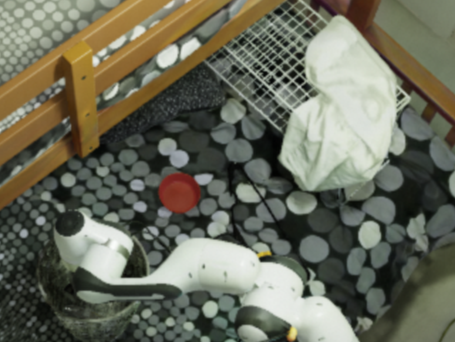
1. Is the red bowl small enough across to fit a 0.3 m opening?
Yes
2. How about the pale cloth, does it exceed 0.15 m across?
Yes
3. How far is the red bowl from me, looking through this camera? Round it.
Approx. 2.6 m
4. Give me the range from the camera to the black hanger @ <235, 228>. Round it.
Approx. 2.6 m
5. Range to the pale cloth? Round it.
Approx. 2.3 m
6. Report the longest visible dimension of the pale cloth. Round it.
Approx. 0.4 m
